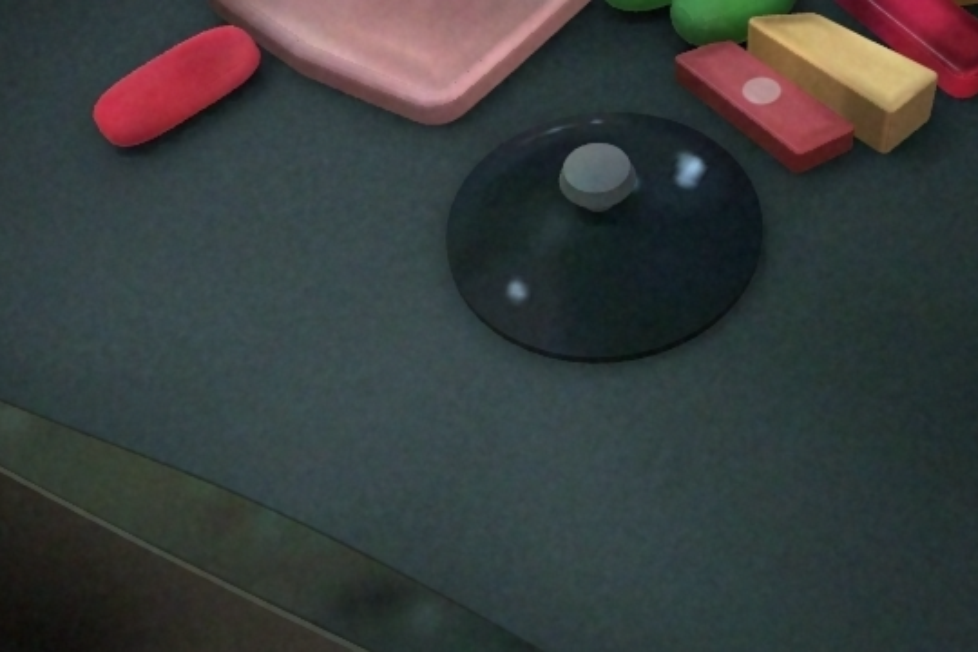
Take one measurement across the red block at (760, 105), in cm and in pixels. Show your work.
True size ≈ 2.8 cm
Edges: (742, 131), (782, 75)
Apparent size = √((782 - 742)² + (131 - 75)²) = 69 px
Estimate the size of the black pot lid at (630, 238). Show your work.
True size ≈ 11.9 cm
Edges: (445, 238), (762, 238)
Apparent size = 762 - 445 = 317 px
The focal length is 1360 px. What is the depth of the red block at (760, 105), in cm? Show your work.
Depth = focal length · true size / apparent size = 1360 · 2.8 / 69 = 55.2 cm
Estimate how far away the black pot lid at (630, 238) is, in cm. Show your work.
Depth = focal length · true size / apparent size = 1360 · 11.9 / 317 = 51.1 cm
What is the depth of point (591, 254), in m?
0.49
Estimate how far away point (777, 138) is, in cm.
52.2
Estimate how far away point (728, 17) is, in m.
0.55
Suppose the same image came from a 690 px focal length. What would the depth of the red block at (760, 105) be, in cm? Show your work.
Depth = focal length · true size / apparent size = 690 · 2.8 / 69 = 28.0 cm
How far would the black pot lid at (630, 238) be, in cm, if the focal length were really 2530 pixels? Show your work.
Depth = focal length · true size / apparent size = 2530 · 11.9 / 317 = 95.0 cm
